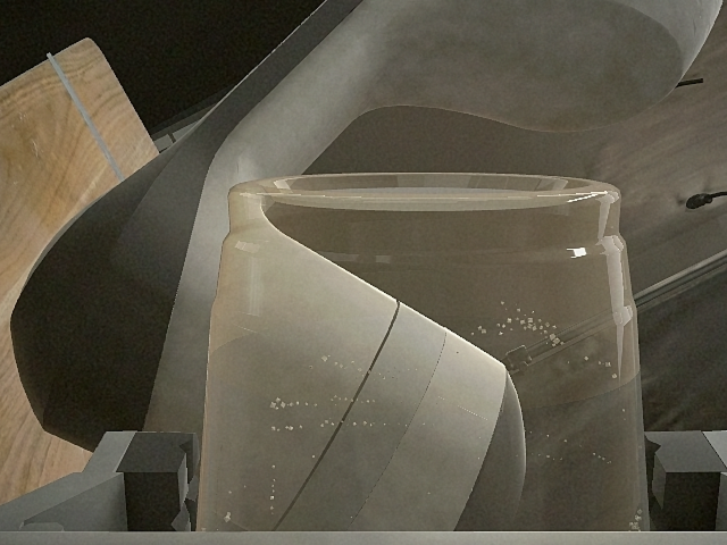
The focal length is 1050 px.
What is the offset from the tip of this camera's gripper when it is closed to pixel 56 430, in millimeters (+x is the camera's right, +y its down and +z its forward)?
(-110, 19, 168)

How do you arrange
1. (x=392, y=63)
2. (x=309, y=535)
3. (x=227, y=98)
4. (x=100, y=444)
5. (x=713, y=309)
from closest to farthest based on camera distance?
1. (x=309, y=535)
2. (x=100, y=444)
3. (x=227, y=98)
4. (x=392, y=63)
5. (x=713, y=309)

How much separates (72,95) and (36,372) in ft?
2.414

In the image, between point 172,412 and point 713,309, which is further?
point 713,309

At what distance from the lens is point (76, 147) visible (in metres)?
0.956

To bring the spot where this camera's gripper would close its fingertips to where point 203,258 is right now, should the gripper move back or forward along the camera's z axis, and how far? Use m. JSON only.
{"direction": "forward", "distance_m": 0.156}

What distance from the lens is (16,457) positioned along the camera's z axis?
1.910 feet

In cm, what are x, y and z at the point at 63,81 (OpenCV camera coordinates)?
(-28.8, -18.4, 101.2)

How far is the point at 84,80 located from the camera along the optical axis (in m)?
1.090

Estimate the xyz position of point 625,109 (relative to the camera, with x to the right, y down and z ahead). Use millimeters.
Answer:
(115, -72, 459)

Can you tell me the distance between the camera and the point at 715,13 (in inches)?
18.08

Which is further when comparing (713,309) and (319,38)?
(713,309)

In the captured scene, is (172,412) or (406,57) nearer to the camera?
(172,412)

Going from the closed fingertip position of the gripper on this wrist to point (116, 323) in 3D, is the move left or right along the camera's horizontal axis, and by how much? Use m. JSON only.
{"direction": "left", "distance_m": 0.084}

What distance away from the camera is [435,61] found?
0.427m

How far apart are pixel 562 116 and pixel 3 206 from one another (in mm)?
433

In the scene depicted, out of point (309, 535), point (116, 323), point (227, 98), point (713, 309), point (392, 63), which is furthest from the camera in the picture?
point (713, 309)

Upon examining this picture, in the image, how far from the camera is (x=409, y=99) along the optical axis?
45.4 centimetres

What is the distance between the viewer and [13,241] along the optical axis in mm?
717

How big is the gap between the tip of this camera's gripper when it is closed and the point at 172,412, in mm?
165

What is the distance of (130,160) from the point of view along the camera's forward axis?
1.115 meters

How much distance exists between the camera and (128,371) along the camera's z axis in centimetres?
32.3

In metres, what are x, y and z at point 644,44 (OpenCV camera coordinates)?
(0.116, -0.094, 0.429)

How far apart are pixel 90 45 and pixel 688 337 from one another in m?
0.870

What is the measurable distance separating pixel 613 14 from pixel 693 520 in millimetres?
301

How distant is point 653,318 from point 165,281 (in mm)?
1268

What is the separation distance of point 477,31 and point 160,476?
0.980ft
